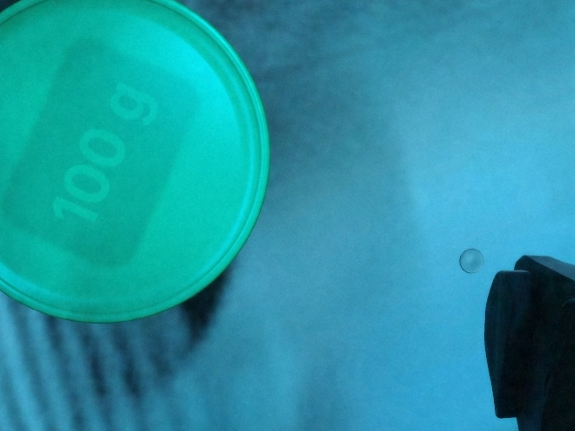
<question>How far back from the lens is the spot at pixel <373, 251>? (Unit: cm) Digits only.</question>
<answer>22.8</answer>
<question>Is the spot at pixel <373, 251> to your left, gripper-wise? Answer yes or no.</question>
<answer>no</answer>
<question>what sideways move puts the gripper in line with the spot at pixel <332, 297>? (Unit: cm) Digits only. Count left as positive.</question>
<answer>-4.2</answer>
